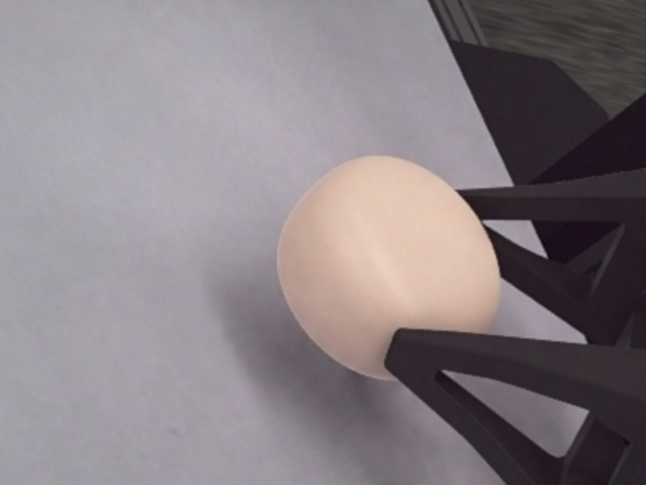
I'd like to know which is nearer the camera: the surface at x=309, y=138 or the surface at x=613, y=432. the surface at x=613, y=432
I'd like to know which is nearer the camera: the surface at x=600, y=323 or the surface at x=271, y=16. the surface at x=600, y=323
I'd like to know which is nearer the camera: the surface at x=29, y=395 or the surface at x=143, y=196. the surface at x=29, y=395
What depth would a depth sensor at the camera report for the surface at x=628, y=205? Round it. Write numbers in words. forty centimetres
